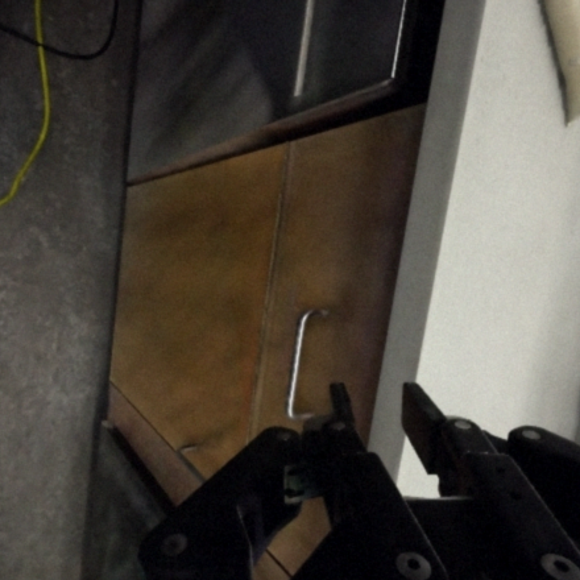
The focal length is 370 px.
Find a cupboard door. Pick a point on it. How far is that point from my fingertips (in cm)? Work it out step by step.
Where the fingertips would meet: pixel (372, 402), depth ≈ 16.7 cm
Cupboard door: pixel (219, 220), depth ≈ 51.6 cm
Ahead = object depth - fingertip depth = 51.6 - 16.7 = 34.9 cm
Right of the fingertips ≈ -13.1 cm
Down from the fingertips ≈ -17.4 cm
Straight-line distance = √(ahead² + right² + down²) = √(34.9² + (-13.1)² + (-17.4)²) = 41.1 cm
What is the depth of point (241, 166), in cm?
47.8
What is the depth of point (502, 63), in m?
0.261
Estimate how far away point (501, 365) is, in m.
0.366
